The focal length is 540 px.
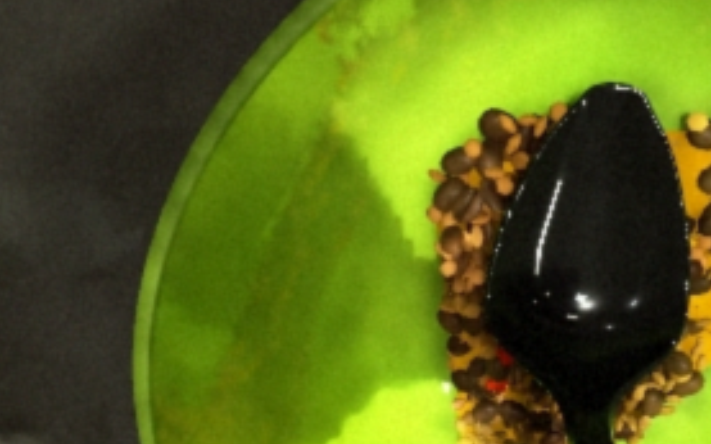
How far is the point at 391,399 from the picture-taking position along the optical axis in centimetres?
16.6

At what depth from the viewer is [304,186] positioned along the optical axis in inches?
5.11

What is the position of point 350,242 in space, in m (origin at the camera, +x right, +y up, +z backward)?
(0.000, -0.007, -0.152)

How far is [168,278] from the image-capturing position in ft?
0.323

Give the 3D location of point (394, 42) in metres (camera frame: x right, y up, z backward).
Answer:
(0.009, 0.032, -0.110)

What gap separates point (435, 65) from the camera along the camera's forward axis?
0.125 metres

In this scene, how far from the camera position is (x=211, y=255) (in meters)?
0.110

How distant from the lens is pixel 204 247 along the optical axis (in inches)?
4.18

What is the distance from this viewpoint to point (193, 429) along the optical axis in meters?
0.113

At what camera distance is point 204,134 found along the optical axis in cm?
9.1
